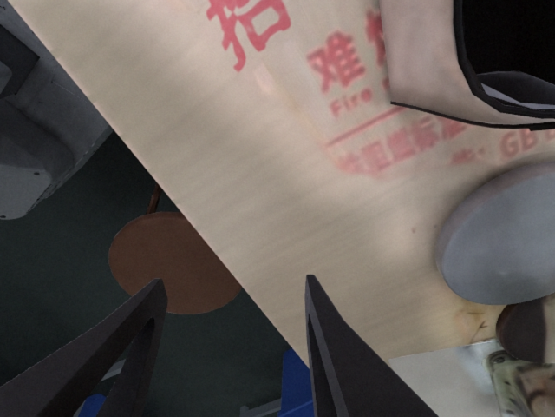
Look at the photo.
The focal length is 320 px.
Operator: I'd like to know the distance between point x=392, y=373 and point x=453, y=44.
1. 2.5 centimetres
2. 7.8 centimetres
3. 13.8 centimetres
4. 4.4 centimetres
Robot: 3. 13.8 centimetres
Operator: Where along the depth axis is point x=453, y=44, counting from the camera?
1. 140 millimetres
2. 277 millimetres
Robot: 1. 140 millimetres
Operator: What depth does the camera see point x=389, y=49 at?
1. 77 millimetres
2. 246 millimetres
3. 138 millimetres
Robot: 2. 246 millimetres
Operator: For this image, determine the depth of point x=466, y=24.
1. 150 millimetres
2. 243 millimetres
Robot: 2. 243 millimetres
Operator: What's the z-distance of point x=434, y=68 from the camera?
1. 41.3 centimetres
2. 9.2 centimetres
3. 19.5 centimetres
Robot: 3. 19.5 centimetres
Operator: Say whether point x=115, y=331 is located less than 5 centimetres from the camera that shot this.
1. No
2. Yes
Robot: 1. No
